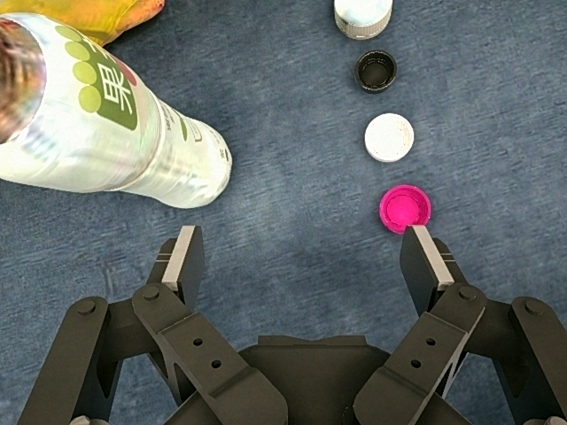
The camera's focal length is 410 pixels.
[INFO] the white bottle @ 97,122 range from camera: 14.7 cm
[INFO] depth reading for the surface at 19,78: 12.8 cm
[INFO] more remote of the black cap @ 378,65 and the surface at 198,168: the black cap @ 378,65
